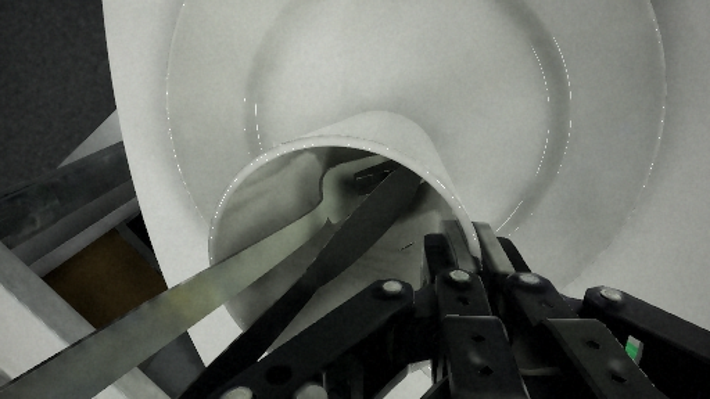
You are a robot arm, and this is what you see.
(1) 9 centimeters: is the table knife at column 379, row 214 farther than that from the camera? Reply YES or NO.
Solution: YES.
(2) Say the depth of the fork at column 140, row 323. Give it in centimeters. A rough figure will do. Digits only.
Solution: 13
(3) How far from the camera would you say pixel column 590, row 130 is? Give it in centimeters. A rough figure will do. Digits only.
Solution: 23
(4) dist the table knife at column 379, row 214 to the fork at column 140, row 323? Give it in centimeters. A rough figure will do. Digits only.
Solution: 10
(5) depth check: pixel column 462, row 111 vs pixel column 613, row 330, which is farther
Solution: pixel column 462, row 111
